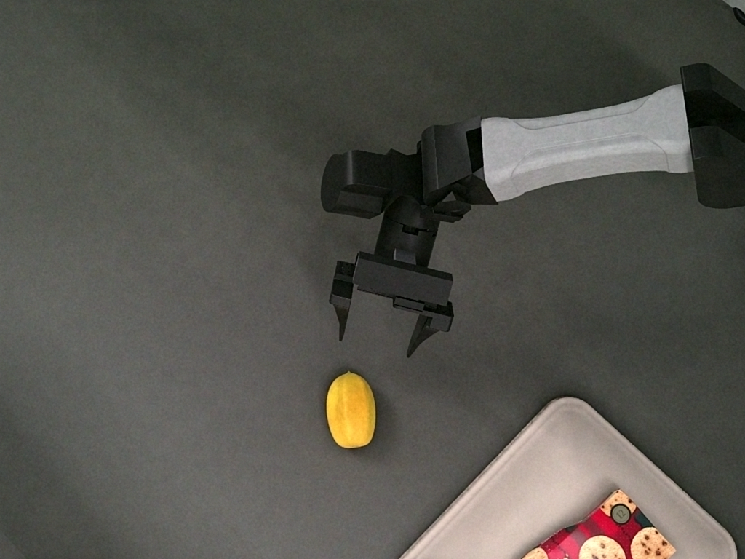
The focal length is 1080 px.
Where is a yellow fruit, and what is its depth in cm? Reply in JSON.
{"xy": [359, 409], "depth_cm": 117.5}
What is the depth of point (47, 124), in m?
1.34
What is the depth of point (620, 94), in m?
1.36
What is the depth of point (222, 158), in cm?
133.1
